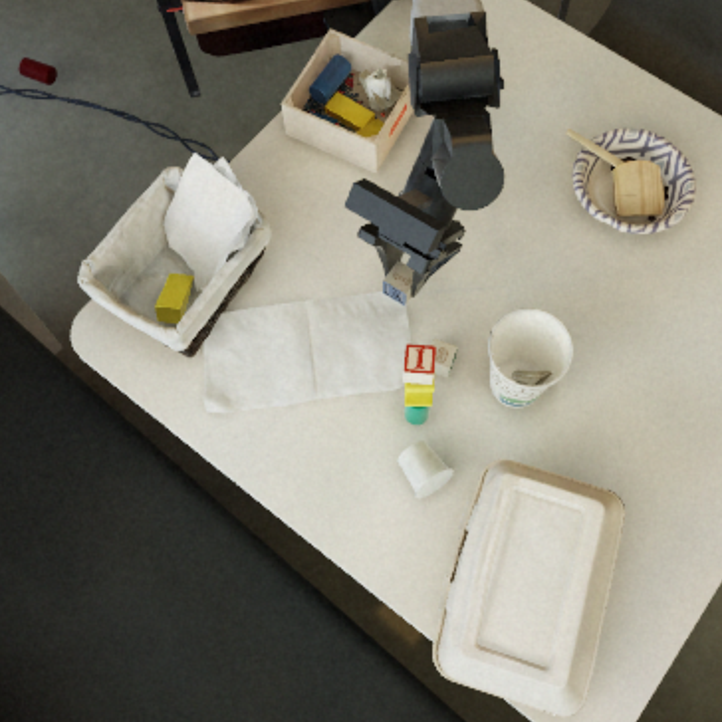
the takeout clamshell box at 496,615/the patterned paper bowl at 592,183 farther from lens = The patterned paper bowl
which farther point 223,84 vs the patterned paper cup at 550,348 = Point 223,84
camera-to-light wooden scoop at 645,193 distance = 43 in
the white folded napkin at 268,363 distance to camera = 41 in
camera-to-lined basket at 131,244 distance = 40 in
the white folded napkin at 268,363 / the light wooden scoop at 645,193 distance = 20 in
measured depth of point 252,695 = 45 in
